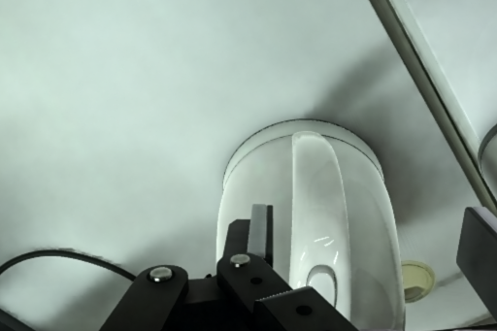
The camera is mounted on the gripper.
would 100 millimeters of forward travel leave the gripper short of the spot at (86, 28)
=> Yes
So is the spot at (375, 288) left of the fingers, or right of them?
=> Right
The spot at (86, 28), left or right of the fingertips, and how much (mm)?
=> Left by 188 millimeters
How big a vertical shift, in the tool frame, aims the gripper at the spot at (86, 28) (mm)?
=> Up by 49 millimeters
To aim the TCP right at the spot at (375, 288), is that up or down in the image?
=> Down
